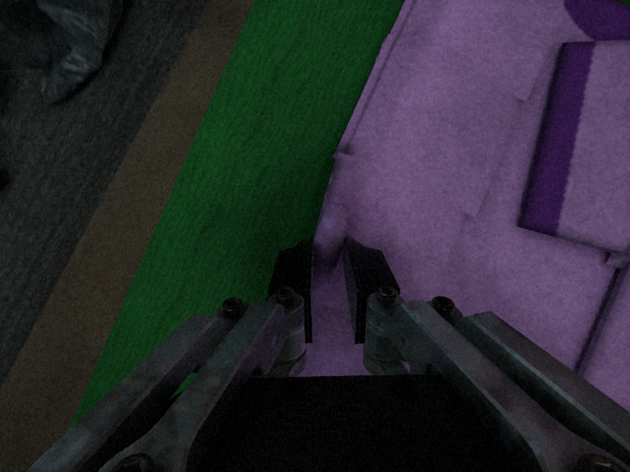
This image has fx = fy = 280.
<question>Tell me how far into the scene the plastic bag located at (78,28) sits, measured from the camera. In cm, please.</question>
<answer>30.9</answer>
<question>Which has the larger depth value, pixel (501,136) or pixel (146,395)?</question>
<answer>pixel (501,136)</answer>
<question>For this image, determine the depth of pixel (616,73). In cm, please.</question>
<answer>14.3</answer>
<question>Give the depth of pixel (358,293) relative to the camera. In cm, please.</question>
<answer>8.0</answer>
